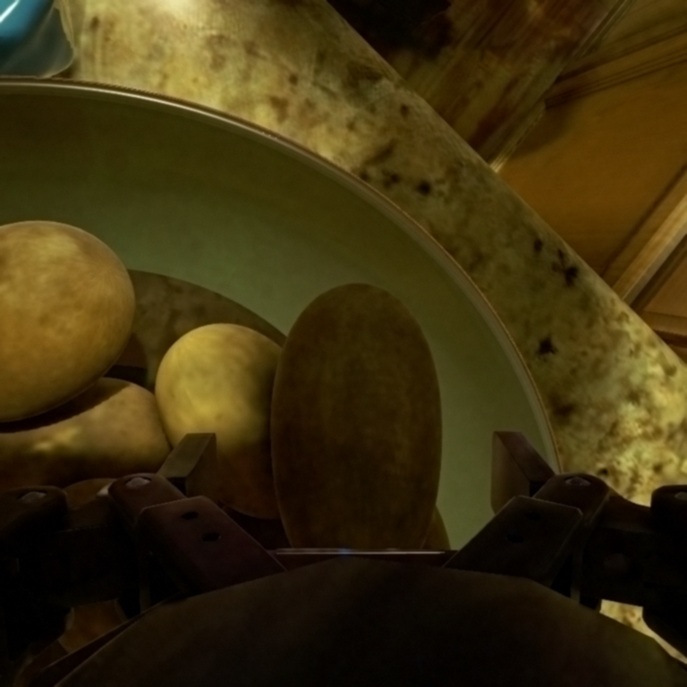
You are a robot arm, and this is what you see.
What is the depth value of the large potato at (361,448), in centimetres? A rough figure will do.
17 centimetres

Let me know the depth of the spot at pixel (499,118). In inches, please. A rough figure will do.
49 inches

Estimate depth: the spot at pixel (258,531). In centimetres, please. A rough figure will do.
24 centimetres

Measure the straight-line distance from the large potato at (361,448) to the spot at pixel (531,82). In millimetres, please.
1245 millimetres

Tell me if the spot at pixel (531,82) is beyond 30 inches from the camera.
Yep

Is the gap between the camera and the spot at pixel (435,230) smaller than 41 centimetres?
Yep

